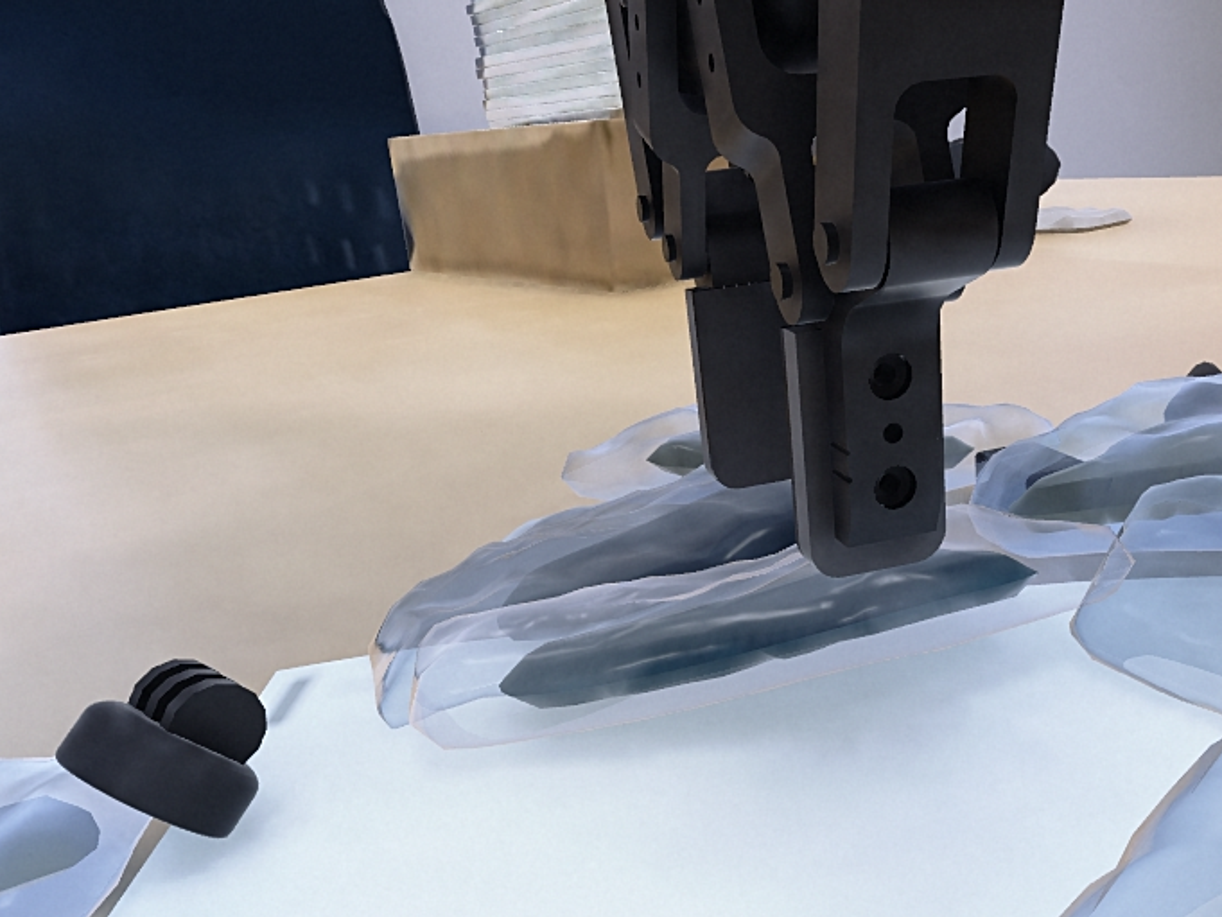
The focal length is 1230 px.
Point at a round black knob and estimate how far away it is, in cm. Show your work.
Location: (205, 725)
Edge pixels: (105, 701), (258, 788)
Size in pixels = sqrt((258 - 105)^2 + (788 - 701)^2) = 176 px
True size: about 2.5 cm
Distance from the camera = focal length * true size / size in pixels = 1230 * 2.5 / 176 = 17.5 cm
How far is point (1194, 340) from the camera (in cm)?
46.9
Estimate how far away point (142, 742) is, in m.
0.17
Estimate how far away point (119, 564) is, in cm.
33.6
